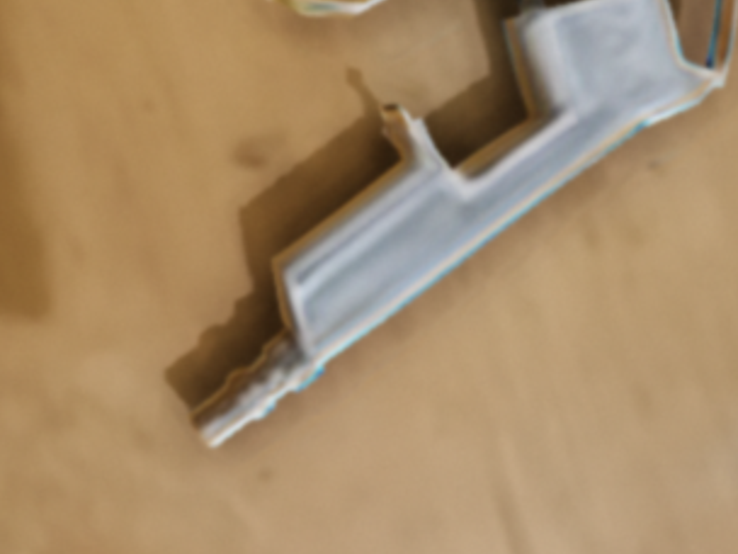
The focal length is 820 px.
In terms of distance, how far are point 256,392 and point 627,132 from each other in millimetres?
82

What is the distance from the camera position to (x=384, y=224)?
155 mm

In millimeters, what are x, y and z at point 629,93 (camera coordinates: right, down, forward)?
(44, -33, 164)

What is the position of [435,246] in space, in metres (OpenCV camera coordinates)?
(0.011, -0.006, 0.158)

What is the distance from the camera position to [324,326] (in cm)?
15.5

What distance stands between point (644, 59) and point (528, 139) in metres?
0.02

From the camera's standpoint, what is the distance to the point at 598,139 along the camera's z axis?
0.538 ft

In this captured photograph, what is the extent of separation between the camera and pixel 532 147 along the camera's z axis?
161 mm

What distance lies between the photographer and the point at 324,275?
0.503 feet

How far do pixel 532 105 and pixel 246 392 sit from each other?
0.08 metres

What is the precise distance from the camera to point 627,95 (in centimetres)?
16.4

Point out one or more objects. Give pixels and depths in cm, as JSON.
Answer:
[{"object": "silver air blow gun", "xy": [392, 232], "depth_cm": 15.6}]

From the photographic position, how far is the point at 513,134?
16.9 cm

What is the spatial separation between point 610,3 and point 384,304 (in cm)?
6.6

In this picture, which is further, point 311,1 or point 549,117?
point 549,117

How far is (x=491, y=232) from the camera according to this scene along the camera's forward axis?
0.528ft
